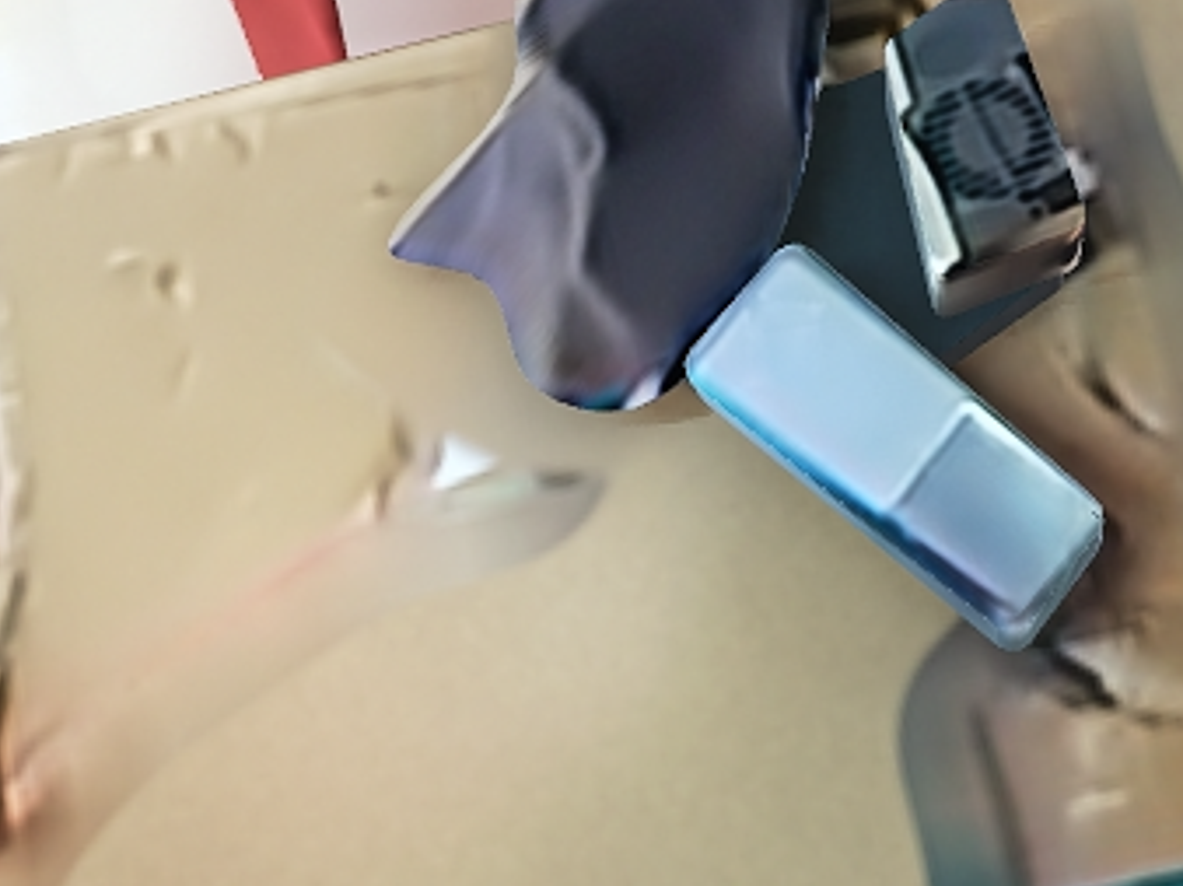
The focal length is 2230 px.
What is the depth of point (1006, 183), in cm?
65.5
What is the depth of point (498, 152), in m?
0.688
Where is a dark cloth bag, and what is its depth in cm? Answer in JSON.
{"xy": [631, 1], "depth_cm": 67.0}
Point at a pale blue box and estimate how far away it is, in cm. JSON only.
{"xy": [855, 379], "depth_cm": 65.1}
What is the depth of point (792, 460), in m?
0.651
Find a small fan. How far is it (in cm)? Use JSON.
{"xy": [950, 110], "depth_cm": 66.3}
